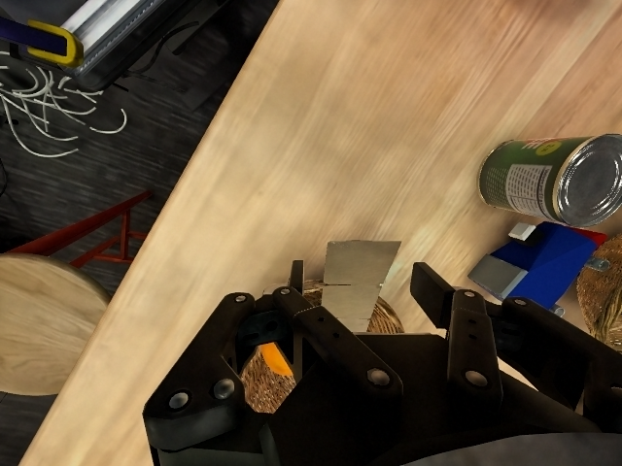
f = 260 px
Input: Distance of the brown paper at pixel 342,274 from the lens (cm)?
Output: 17.9 centimeters
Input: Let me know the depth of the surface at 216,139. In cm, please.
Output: 20.7 centimeters
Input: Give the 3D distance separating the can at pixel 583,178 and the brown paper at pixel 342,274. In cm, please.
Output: 18.7 centimeters
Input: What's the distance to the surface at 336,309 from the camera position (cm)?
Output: 21.4 centimeters
